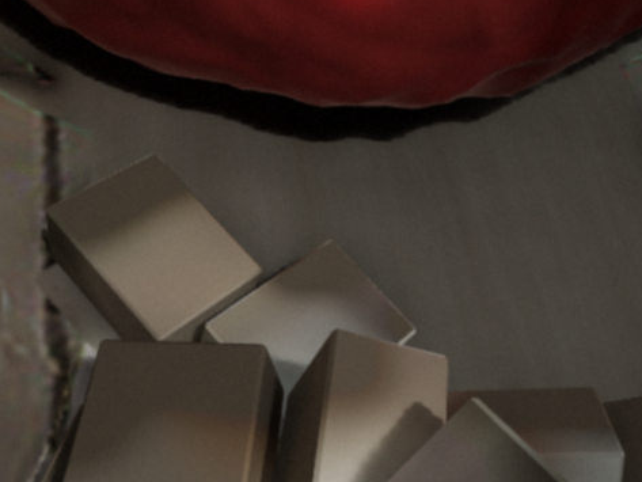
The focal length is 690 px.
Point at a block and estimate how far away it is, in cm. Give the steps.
Position in the image: (179, 431)
Opposite edges: (69, 454), (272, 481)
Apparent size = √((272 − 69)² + (481 − 454)²) = 205 px
Real size ≈ 3.0 cm
Distance = focal length × real size / apparent size = 690 × 3.0 / 205 = 10.1 cm
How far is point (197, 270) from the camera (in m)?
0.14
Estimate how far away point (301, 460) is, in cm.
9.6
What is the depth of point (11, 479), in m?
0.13
